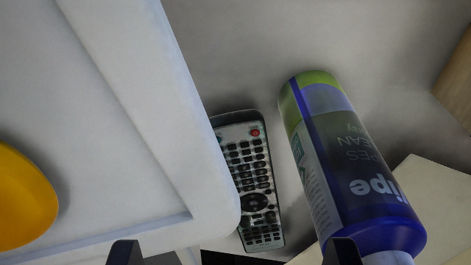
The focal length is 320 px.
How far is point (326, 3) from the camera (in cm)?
21.2
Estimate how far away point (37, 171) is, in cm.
12.1
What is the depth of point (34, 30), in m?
0.095
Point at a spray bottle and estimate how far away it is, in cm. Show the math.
Pixel: (350, 182)
Edge pixels: (305, 195), (379, 152)
Span in the image = √((379 − 305)² + (195 − 152)²) = 86 px
Real span ≈ 4.8 cm
Distance = focal length × real span / span in the image = 320 × 4.8 / 86 = 17.9 cm
